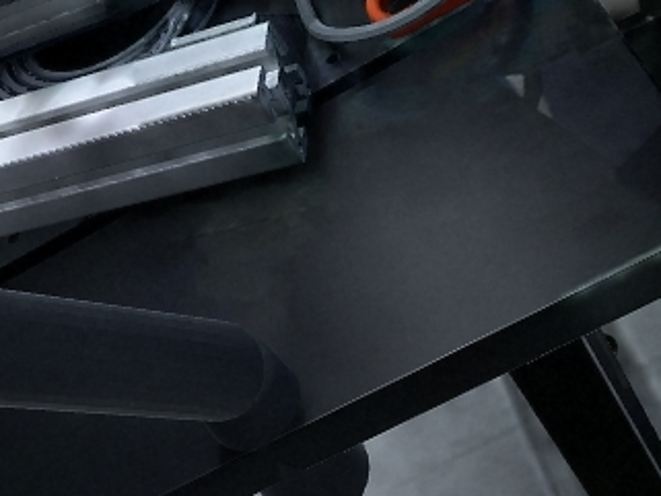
camera range to point [215, 348]	40.5 centimetres
point [198, 36]–point [68, 241] distance	10.2 centimetres
camera range to point [563, 52]	49.1 centimetres
camera range to point [443, 359]	43.3 centimetres
point [116, 180] camera depth	52.5 centimetres
distance from camera to point [101, 470]	46.8 centimetres
point [198, 36] distance to camera	51.7 centimetres
point [116, 180] → point [101, 470] length	11.7 centimetres
